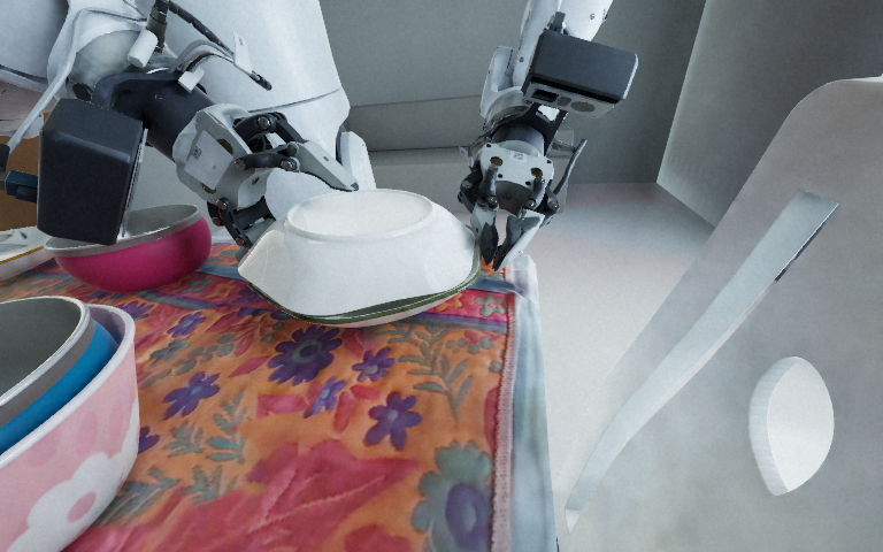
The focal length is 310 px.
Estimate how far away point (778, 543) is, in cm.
12.7
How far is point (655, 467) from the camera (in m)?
0.198
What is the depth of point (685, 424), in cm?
18.3
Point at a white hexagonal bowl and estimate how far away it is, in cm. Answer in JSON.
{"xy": [373, 259], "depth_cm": 20.1}
